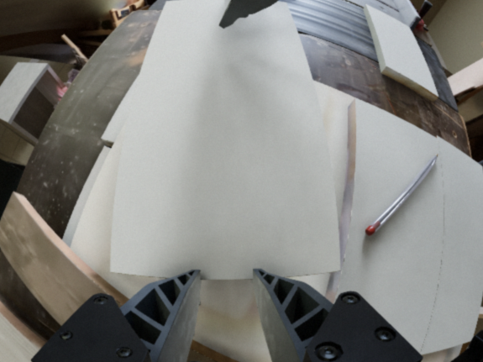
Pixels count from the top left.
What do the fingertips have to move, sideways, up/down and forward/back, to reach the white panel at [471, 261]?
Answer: You'd move 28.0 cm right, 4.0 cm down and 1.4 cm forward.
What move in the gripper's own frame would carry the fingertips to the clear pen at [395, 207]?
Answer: 13.7 cm right, 3.0 cm up and 3.3 cm forward from the fingertips.
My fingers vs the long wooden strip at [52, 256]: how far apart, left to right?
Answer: 14.4 cm left or so.
